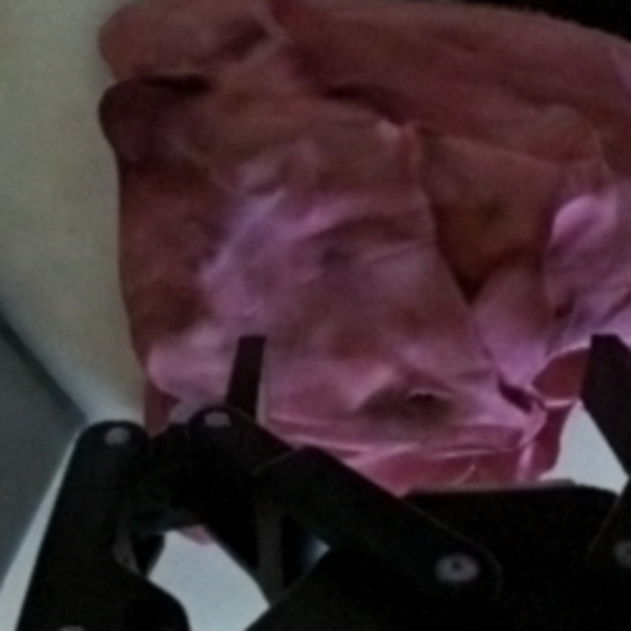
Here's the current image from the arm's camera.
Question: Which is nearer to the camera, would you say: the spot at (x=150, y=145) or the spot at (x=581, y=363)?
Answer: the spot at (x=150, y=145)

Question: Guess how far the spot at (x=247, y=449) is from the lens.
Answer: ~108 millimeters

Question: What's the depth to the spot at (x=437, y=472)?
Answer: ~219 millimeters

